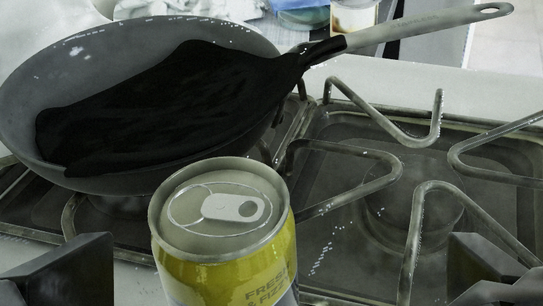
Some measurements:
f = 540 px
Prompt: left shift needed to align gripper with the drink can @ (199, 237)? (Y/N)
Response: Y

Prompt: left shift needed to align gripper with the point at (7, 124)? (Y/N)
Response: Y

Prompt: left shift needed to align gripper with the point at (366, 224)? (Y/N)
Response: N

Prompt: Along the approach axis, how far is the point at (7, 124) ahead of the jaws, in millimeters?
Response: 237 mm

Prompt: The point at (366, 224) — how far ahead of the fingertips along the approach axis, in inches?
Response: 11 in

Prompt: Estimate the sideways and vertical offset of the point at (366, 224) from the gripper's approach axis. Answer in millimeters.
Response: right by 47 mm / down by 44 mm

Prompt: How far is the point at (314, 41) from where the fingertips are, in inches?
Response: 11 in

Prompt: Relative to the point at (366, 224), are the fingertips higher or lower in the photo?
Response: lower

